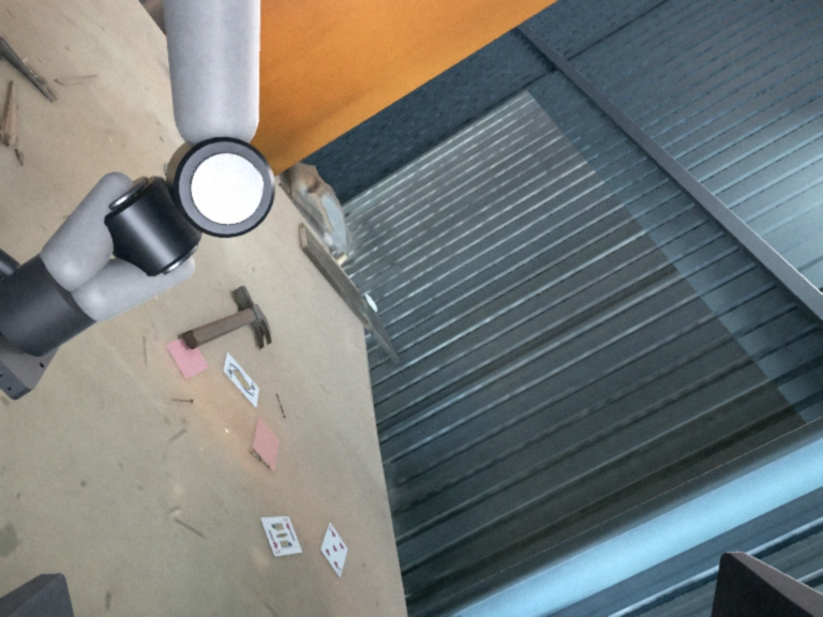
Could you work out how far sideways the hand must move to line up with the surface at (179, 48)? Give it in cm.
Left: 12.6 cm.
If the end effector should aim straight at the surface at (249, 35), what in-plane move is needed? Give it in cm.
Left: 8.5 cm; up: 4.7 cm.
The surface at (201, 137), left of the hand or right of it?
Left.
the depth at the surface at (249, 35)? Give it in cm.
Roughly 49.4 cm.
